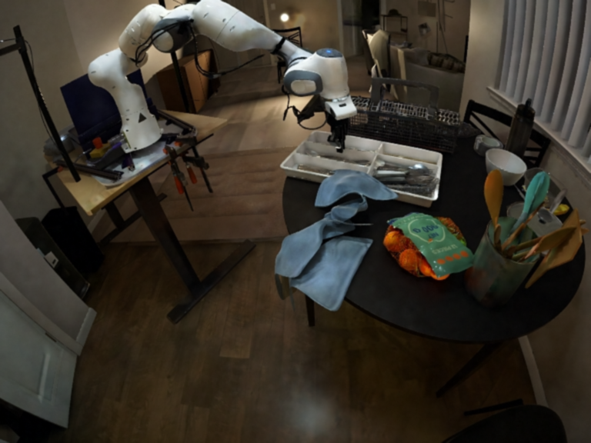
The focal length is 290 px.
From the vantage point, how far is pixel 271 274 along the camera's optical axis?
5.195 feet

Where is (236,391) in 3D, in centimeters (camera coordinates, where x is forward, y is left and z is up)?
(111.2, 25.8, -74.7)

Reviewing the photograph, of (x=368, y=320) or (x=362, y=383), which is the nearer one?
(x=362, y=383)

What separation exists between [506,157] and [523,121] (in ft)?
0.497

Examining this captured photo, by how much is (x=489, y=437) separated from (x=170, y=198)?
2423 millimetres

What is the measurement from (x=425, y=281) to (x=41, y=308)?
1.653 meters

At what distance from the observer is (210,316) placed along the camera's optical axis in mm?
1414

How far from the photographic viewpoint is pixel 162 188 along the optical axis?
2.344 m

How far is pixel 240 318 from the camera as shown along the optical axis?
1.393 metres

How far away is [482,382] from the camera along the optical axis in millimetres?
980

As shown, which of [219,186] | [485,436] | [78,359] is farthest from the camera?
[219,186]

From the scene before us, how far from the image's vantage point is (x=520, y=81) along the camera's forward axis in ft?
3.272

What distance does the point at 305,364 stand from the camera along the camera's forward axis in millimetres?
1188

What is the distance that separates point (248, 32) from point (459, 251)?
746mm

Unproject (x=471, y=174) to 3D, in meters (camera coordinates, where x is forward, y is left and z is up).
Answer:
(0.895, -0.623, 0.168)

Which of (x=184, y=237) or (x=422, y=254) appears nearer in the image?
(x=422, y=254)

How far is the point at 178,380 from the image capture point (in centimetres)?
115.5
